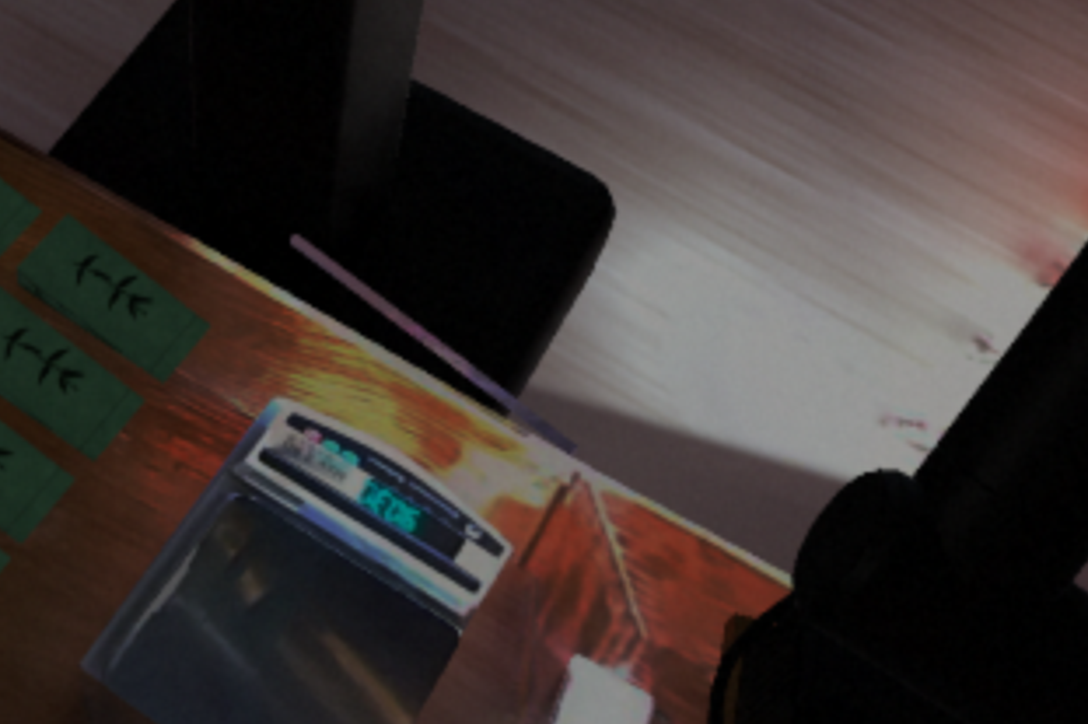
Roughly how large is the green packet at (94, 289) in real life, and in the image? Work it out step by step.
Physical span ≈ 13.3 cm
Opposite edges: (38, 245), (184, 359)
Span in the image = √((184 - 38)² + (359 - 245)²) = 185 px
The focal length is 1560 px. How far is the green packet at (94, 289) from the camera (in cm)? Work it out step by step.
Depth = focal length × physical span / span in the image = 1560 × 13.3 / 185 = 112.2 cm
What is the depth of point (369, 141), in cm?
144.3
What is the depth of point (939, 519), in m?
0.627
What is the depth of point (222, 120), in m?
1.392
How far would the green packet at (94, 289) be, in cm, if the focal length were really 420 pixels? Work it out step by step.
Depth = focal length × physical span / span in the image = 420 × 13.3 / 185 = 30.2 cm
